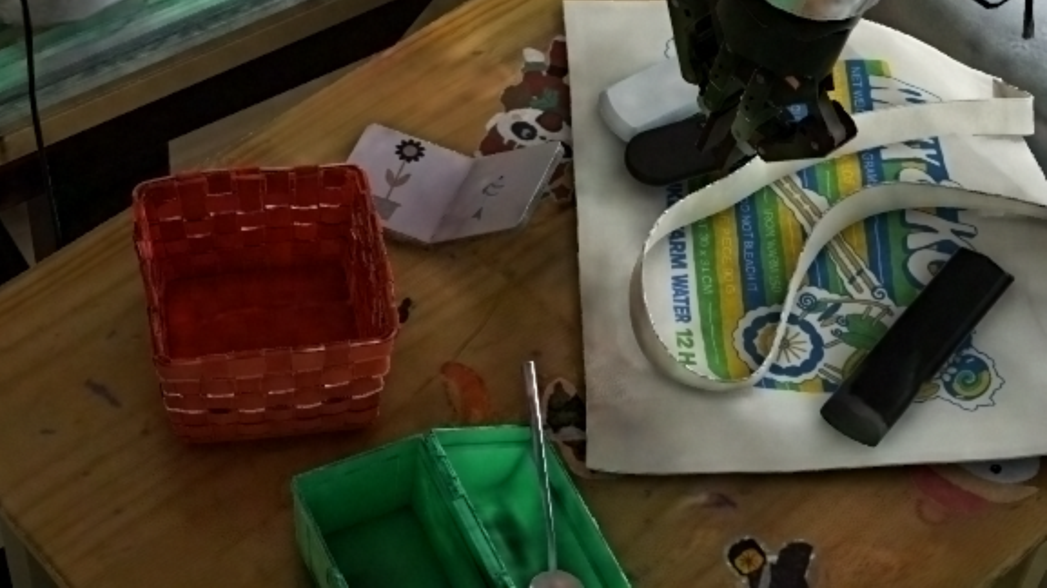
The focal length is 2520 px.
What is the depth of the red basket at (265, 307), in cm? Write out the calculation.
Physical size ≈ 15.2 cm
Opposite edges: (251, 165), (285, 435)
Apparent size = √((285 - 251)² + (435 - 165)²) = 272 px
Depth = focal length · physical size / apparent size = 2520 · 15.2 / 272 = 140.8 cm
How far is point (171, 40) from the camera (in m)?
1.851
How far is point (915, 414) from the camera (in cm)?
142.2
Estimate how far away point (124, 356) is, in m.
1.436
